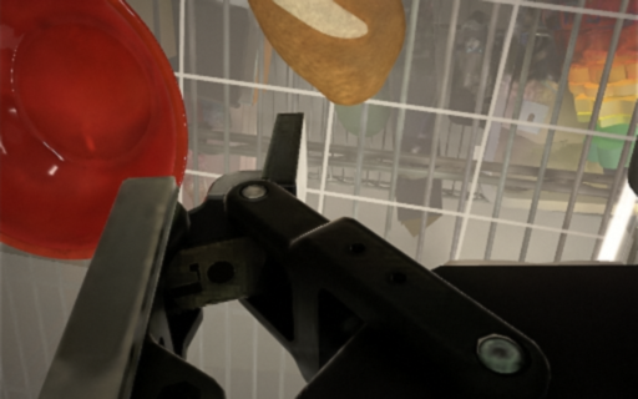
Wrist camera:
pixel (138, 293) camera distance: 8 centimetres.
camera-to-pixel (465, 341) distance: 8 centimetres.
d(pixel (431, 333), pixel (138, 293)): 4 centimetres.
pixel (111, 293) z distance from camera: 8 centimetres.
